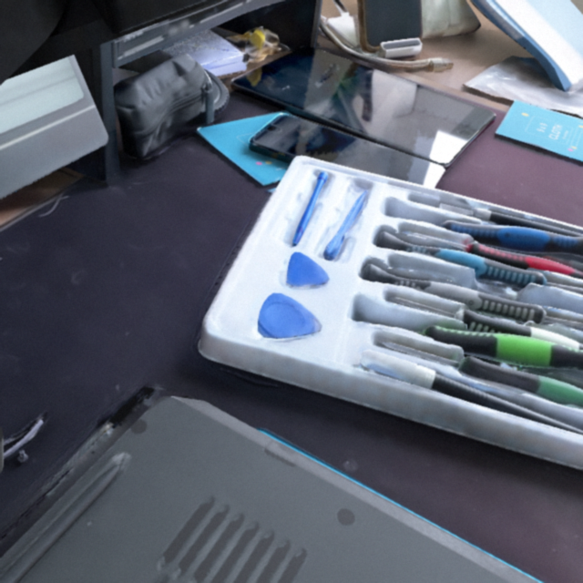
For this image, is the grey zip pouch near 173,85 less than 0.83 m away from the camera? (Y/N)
Y.
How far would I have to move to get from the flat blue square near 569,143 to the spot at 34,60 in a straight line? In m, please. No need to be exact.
0.54 m.
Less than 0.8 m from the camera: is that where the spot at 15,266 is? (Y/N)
Y.
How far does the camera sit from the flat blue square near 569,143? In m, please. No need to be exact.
0.58 m.
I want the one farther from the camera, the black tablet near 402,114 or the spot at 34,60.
The black tablet near 402,114.
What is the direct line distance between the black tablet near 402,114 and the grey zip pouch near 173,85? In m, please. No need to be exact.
0.21 m.
